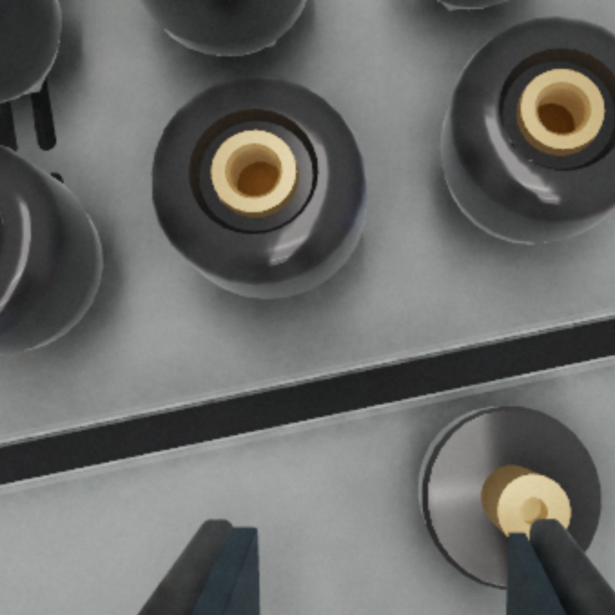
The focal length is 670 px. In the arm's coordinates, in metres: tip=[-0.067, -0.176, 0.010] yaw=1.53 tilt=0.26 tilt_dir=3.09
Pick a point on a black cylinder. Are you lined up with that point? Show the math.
Black cylinder: at (556, 98)
Where the gripper would land: (377, 529)
Gap right in the image: about 0.026 m
Gap up in the image: about 0.070 m
Image right, in the arm's axes = (cos(yaw), sin(yaw)) = (cos(1.53), sin(1.53)) = (0.041, 0.999)
Image up, in the arm's axes = (-sin(yaw), cos(yaw)) = (-0.999, 0.041)
Move = gap right * image right + gap up * image up = 0.026 * (0.041, 0.999) + 0.070 * (-0.999, 0.041) = (-0.069, 0.029) m
New position = tip + move = (-0.067, -0.176) + (-0.069, 0.029) = (-0.136, -0.147) m
Length of the move = sqrt((-0.069)^2 + 0.029^2) = 0.075 m
Lined up (within 0.02 m)? 0.075 >= 0.02, so no
